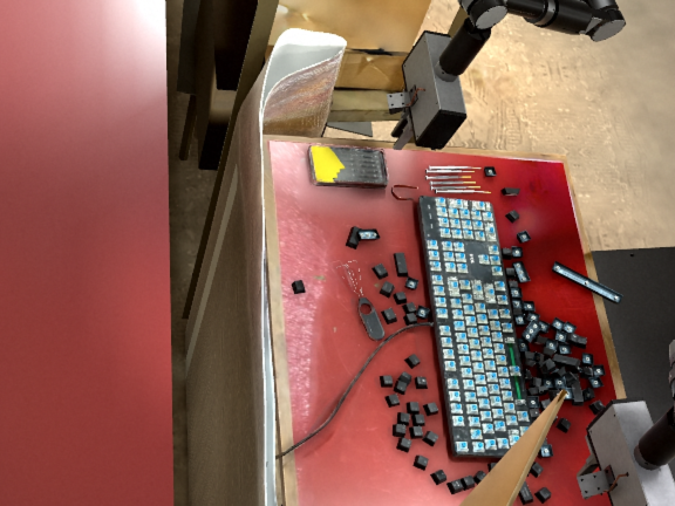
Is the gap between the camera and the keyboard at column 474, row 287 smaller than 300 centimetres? Yes.
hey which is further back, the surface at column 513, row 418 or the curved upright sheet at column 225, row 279 That would be the curved upright sheet at column 225, row 279.
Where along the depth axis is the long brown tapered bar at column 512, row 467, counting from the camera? About 105 centimetres from the camera.
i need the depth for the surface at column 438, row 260 The surface at column 438, row 260 sits about 183 centimetres away.
